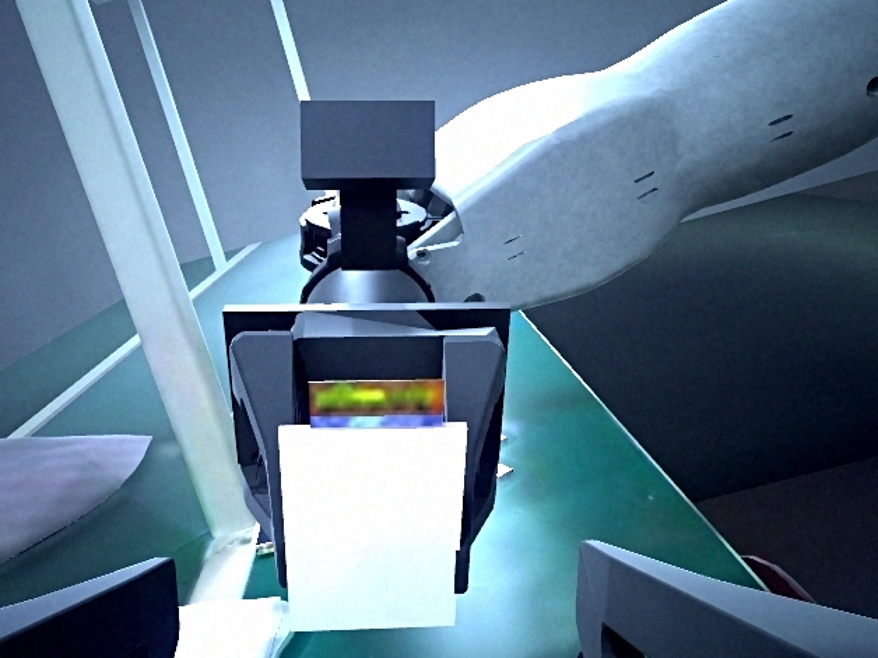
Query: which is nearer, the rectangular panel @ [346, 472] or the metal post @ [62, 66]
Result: rectangular panel
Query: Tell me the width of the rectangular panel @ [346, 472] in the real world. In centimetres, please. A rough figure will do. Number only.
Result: 4
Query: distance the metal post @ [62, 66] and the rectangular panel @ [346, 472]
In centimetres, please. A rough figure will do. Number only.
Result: 49
